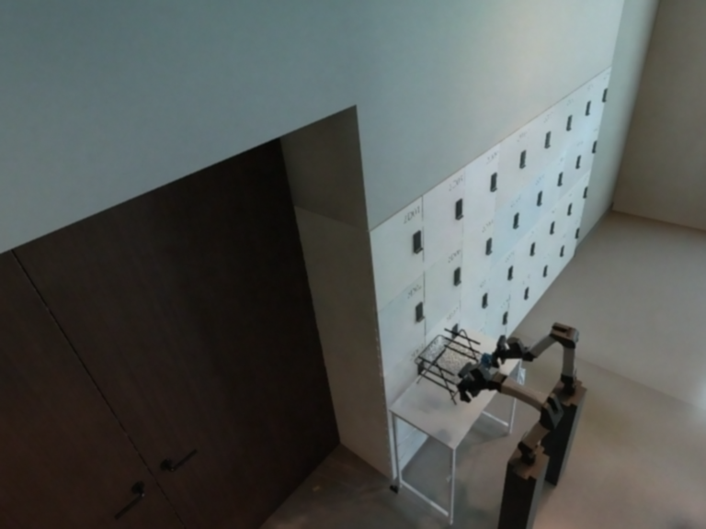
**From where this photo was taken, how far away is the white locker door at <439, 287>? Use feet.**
8.2 ft.

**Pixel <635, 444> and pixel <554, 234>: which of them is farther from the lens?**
Pixel <554, 234>.

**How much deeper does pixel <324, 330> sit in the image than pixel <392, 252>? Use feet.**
1.6 ft.

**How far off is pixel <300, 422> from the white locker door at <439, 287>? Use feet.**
3.8 ft.

